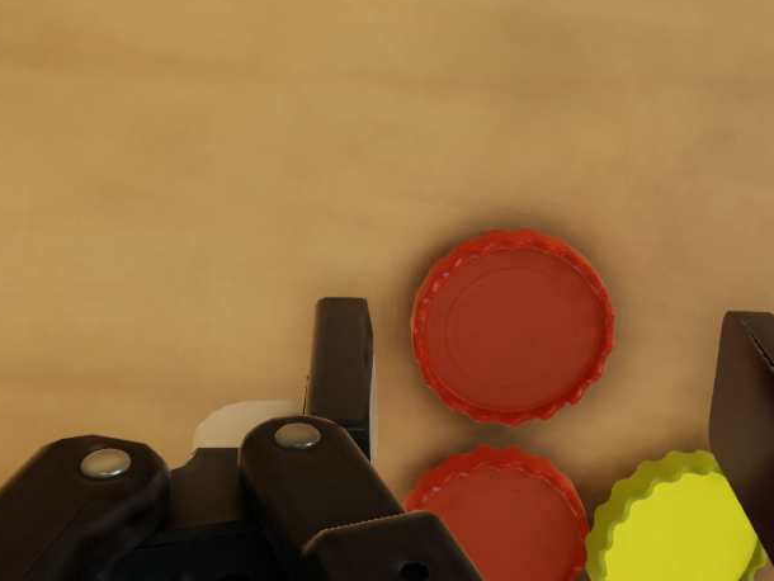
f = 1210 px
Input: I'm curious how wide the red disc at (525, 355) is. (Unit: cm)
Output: approx. 3.1 centimetres
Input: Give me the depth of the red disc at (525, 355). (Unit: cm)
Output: approx. 18.9 centimetres
